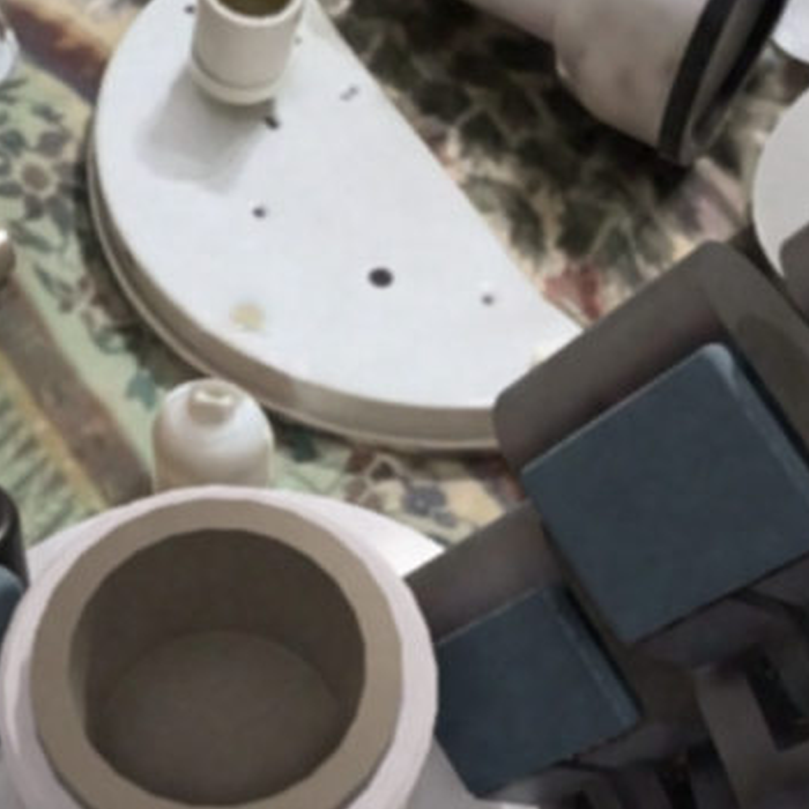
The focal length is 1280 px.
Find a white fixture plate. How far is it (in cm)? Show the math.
Position in the image: (287, 197)
Opposite edges: (162, 344), (425, 144)
Apparent span = √((425 − 162)² + (344 − 144)²) = 330 px
Real span ≈ 13.1 cm
Distance from the camera = focal length × real span / apparent span = 1280 × 13.1 / 330 = 50.8 cm
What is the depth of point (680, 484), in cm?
10.5
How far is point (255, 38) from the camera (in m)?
0.463
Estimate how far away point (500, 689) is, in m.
0.130
